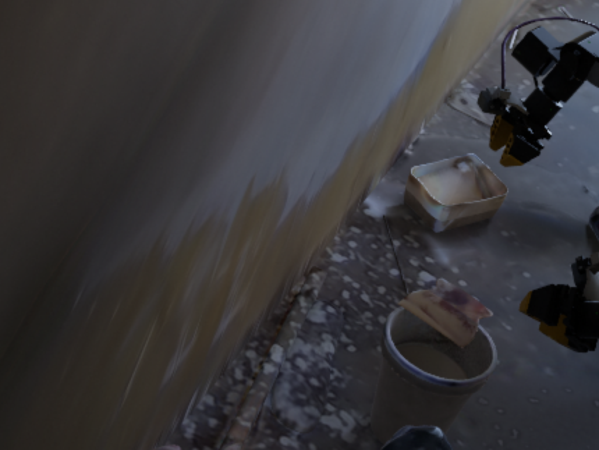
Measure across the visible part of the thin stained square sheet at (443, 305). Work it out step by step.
Actual size ≈ 11.2 cm
Opposite edges: (420, 289), (477, 329)
Size in the image = √((477 − 420)² + (329 − 289)²) = 70 px
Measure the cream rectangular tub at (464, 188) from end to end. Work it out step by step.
Actual size ≈ 18.2 cm
Opposite edges: (406, 204), (500, 180)
Size in the image = √((500 − 406)² + (204 − 180)²) = 97 px
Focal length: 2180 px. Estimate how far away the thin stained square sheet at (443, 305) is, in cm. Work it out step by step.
Depth = focal length × actual size / size in the image = 2180 × 11.2 / 70 = 348.8 cm
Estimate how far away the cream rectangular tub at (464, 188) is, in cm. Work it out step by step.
Depth = focal length × actual size / size in the image = 2180 × 18.2 / 97 = 409.0 cm
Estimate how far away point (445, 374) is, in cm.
343.7
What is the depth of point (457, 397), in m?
3.352
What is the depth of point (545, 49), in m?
3.767
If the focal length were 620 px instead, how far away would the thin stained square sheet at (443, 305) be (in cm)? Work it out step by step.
Depth = focal length × actual size / size in the image = 620 × 11.2 / 70 = 99.2 cm
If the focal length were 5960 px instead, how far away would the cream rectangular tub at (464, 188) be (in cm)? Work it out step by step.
Depth = focal length × actual size / size in the image = 5960 × 18.2 / 97 = 1118.3 cm
